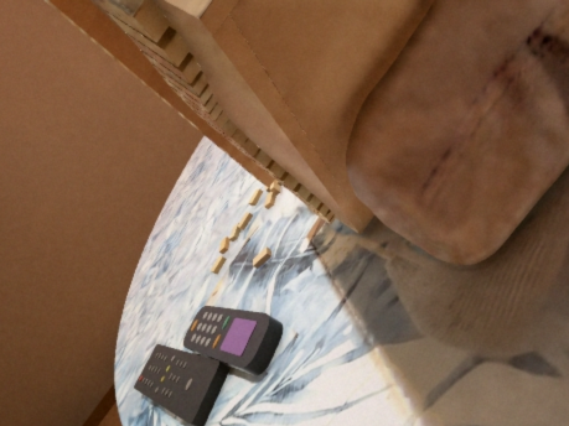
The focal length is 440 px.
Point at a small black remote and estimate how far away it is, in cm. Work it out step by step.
Location: (252, 339)
Edges: (222, 362), (243, 309)
Apparent size = √((243 - 222)² + (362 - 309)²) = 57 px
Real size ≈ 4.3 cm
Distance from the camera = focal length · real size / apparent size = 440 · 4.3 / 57 = 33.2 cm
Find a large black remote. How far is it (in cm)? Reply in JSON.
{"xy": [190, 390], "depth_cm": 34.9}
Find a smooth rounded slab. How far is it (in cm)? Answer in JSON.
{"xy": [491, 73], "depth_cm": 17.2}
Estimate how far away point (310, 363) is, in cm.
27.1
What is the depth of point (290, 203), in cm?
43.2
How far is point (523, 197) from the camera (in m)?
0.194
